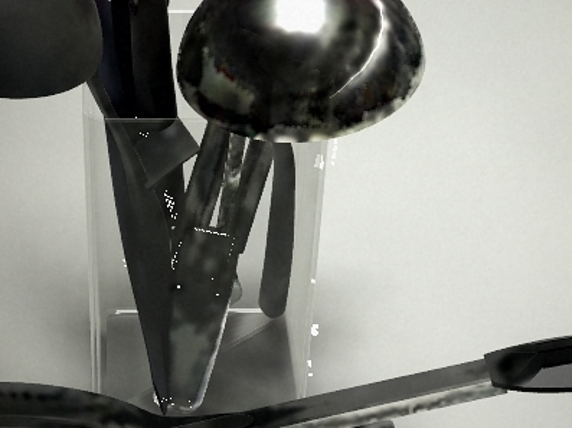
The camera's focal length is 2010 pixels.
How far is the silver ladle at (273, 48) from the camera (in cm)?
70.0
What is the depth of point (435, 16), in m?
1.29
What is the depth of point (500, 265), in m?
1.04
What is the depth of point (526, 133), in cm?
116.5
